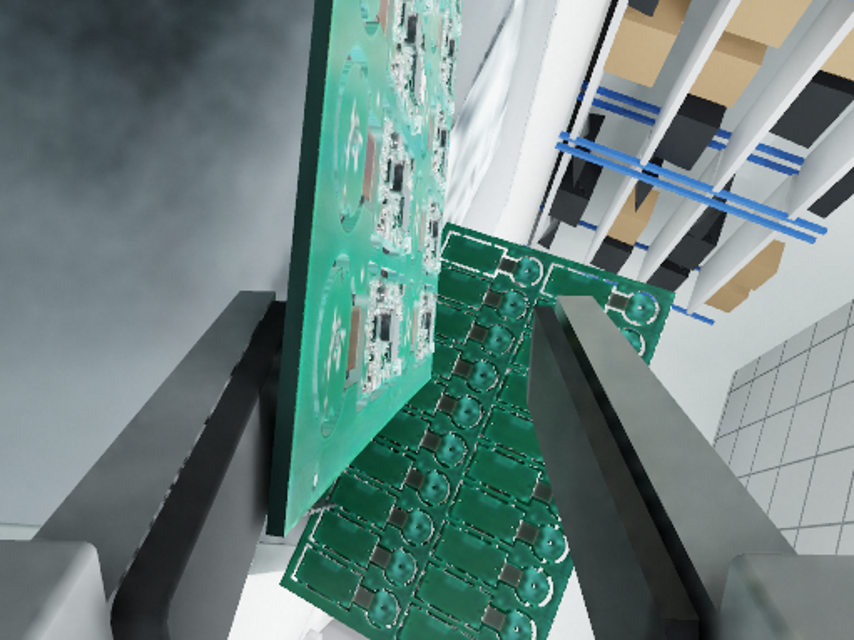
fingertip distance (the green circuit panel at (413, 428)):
11.8in
